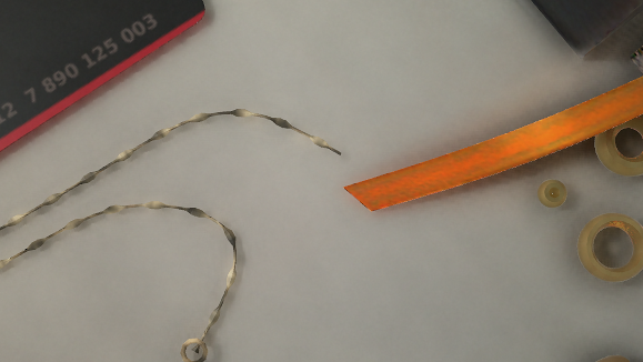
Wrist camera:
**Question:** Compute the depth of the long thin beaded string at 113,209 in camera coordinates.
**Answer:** 20.4 cm.

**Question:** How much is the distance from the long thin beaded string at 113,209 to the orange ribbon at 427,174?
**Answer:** 6.7 cm.

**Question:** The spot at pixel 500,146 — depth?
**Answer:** 20.1 cm.

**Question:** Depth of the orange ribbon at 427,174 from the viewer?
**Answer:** 20.3 cm.

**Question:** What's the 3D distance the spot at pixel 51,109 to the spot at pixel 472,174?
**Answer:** 9.1 cm.

